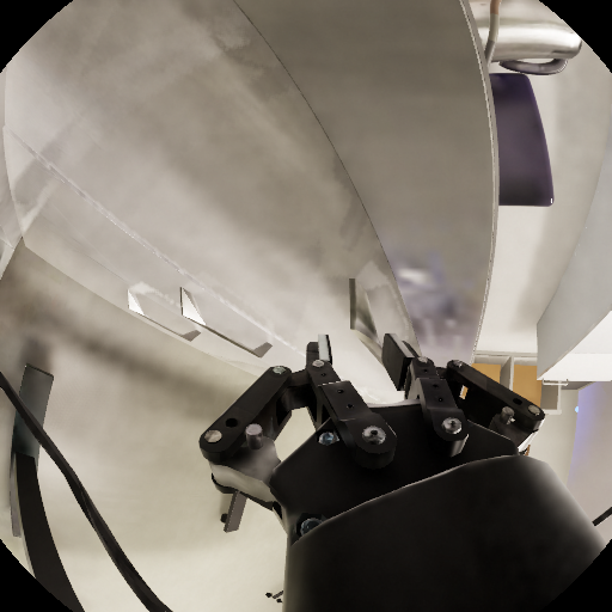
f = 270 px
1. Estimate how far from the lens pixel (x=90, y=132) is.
8.4 centimetres
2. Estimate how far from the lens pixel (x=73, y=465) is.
51.4 centimetres
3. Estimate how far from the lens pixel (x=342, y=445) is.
7.5 centimetres
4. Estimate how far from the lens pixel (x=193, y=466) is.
93.5 centimetres
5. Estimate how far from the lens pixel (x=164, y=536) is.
74.2 centimetres
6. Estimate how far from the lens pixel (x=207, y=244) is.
16.8 centimetres
